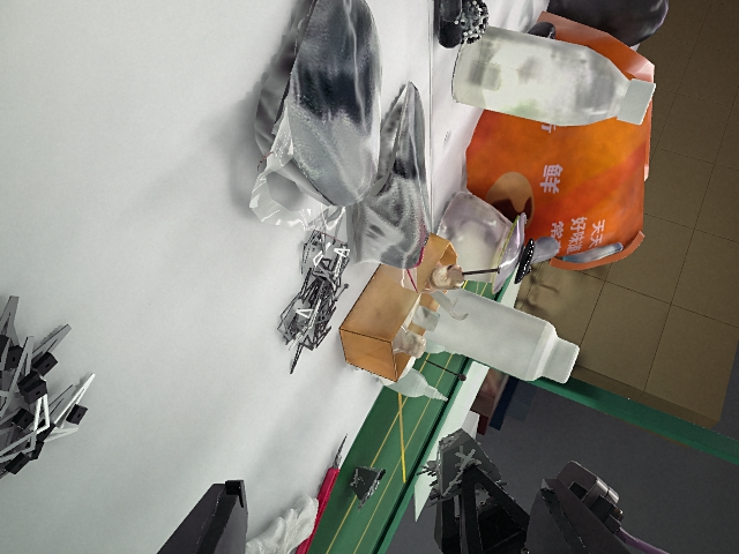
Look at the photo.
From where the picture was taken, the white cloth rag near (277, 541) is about 18.8 in away.
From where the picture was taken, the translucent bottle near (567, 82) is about 19.3 in away.
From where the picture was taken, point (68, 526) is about 9.9 in away.
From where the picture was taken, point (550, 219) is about 27.5 in away.
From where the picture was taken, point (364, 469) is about 31.8 in away.
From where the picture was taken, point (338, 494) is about 31.0 in away.
